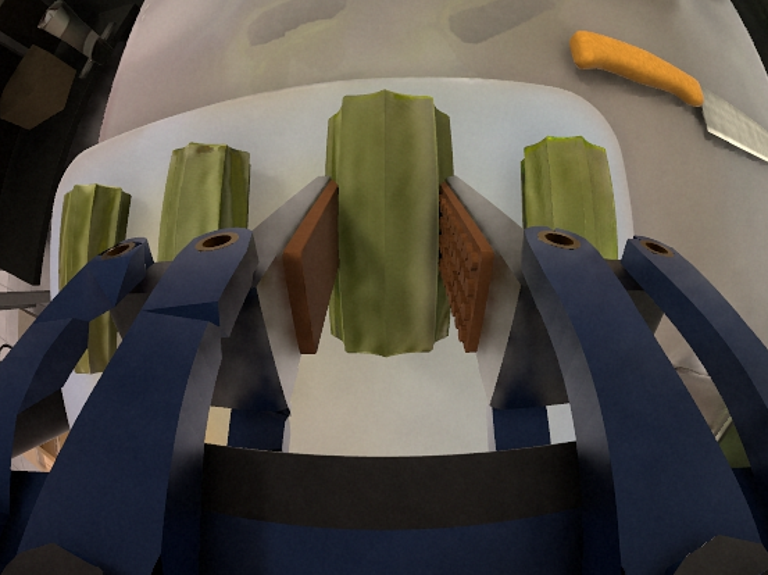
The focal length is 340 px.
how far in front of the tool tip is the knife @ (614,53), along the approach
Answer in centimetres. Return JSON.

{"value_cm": 10.8}

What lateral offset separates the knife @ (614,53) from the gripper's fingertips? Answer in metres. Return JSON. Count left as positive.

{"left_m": -0.145}

